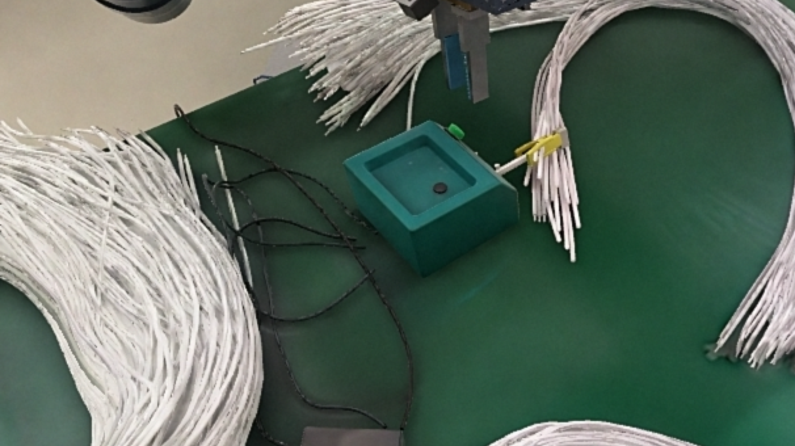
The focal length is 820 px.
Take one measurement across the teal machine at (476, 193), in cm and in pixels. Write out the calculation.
True span ≈ 11.4 cm
Edge pixels: (434, 122), (500, 233)
Span in the image = √((500 − 434)² + (233 − 122)²) = 129 px
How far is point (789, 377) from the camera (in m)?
0.663
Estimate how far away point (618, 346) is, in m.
0.671
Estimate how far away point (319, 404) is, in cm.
62.3
